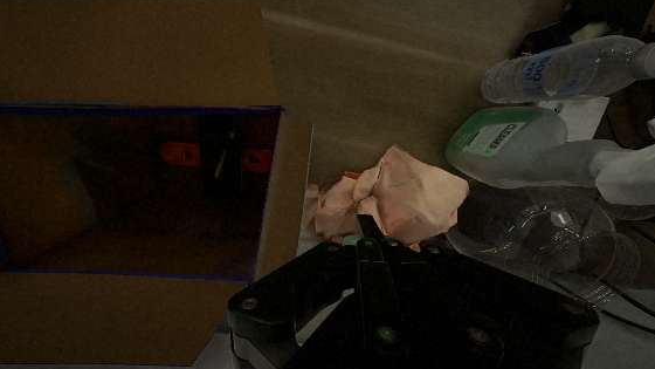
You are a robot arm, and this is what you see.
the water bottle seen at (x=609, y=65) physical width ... 6.3cm
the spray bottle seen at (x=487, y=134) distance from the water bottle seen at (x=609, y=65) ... 12.7cm
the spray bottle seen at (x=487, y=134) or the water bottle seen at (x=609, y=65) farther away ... the spray bottle
